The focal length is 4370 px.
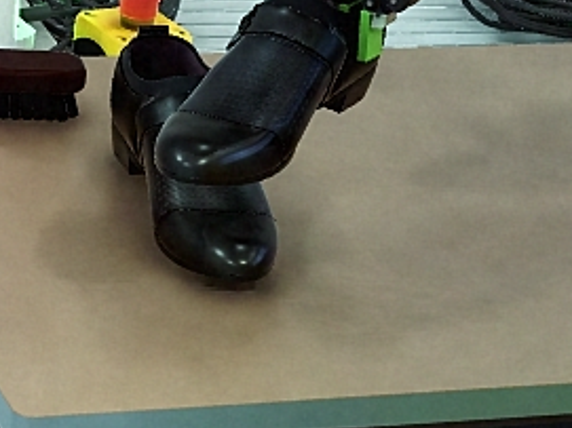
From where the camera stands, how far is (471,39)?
392.5 centimetres

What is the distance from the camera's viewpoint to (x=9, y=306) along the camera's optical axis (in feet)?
9.761

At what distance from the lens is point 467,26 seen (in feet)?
12.973

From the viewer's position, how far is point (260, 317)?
3.006 metres

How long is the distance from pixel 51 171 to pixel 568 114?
0.453 m

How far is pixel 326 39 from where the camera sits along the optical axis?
9.801ft

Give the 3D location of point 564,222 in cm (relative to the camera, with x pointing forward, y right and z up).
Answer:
(322.1, 20.5, -0.6)

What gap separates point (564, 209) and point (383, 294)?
0.764ft

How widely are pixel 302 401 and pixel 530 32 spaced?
1.088 meters

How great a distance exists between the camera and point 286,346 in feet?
9.736

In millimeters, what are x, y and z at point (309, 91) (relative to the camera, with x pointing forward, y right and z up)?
(2971, 16, 83)

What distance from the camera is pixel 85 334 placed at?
2949mm

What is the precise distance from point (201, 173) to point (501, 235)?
35.9cm

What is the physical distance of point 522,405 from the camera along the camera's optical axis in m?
2.962
